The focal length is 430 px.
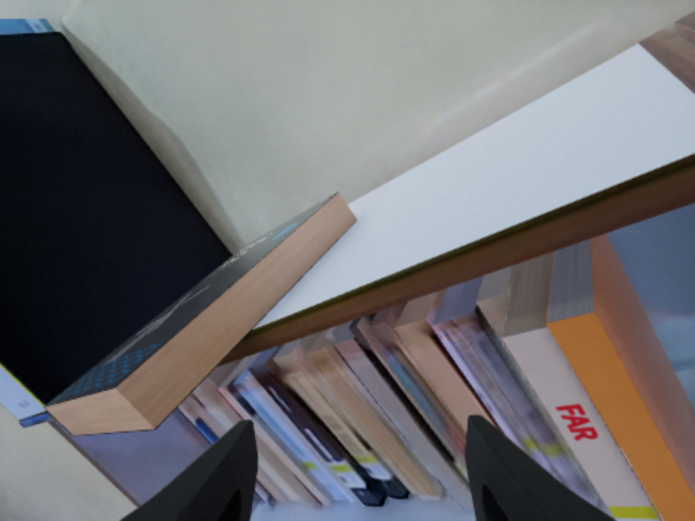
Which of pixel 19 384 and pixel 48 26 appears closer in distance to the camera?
pixel 19 384

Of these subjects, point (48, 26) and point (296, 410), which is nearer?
point (296, 410)

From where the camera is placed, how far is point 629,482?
0.256 metres

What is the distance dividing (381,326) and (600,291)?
16.0cm

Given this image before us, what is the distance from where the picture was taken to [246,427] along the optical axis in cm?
9.8

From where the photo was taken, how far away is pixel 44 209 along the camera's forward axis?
0.420 meters

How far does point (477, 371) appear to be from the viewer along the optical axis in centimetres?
32.2

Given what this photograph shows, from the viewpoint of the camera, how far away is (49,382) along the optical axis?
1.260ft

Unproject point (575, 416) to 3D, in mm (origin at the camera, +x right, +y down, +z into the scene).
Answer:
(134, 91, 247)

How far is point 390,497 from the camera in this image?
1.543 ft

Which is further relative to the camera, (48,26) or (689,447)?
(48,26)

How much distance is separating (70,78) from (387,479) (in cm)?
55.6

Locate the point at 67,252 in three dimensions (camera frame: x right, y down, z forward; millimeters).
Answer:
(-271, -8, 425)

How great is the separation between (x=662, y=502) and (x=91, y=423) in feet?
1.103

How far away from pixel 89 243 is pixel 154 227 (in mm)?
74

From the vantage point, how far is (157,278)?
0.485 metres

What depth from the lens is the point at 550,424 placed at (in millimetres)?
320
